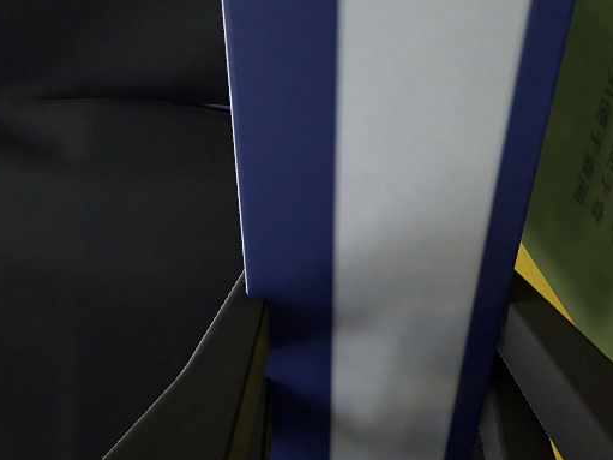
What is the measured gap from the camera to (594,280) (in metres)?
0.194

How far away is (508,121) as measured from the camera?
0.070 meters

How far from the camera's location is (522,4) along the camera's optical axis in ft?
0.206

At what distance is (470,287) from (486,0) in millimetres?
38

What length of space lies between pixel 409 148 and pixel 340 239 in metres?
0.015

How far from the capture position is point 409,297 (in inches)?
3.39

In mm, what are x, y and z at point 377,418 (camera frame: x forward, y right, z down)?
(101, 11, 30)

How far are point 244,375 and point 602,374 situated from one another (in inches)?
1.57

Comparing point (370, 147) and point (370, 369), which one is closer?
point (370, 147)

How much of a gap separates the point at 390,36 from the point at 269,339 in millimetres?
47

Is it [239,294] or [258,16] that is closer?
[258,16]

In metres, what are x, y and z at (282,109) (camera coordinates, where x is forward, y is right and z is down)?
(0.071, -0.003, -0.013)

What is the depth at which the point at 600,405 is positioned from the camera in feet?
0.215

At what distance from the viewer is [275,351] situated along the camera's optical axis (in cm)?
9.3

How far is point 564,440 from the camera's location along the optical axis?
7.1 cm

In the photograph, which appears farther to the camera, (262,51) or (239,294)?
(239,294)

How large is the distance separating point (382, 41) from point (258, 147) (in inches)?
0.73

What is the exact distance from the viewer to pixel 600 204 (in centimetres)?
18.7

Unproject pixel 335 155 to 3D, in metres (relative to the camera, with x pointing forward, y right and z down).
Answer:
(0.074, 0.003, -0.009)

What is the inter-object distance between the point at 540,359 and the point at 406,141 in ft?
0.102

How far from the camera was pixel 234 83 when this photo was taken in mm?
69
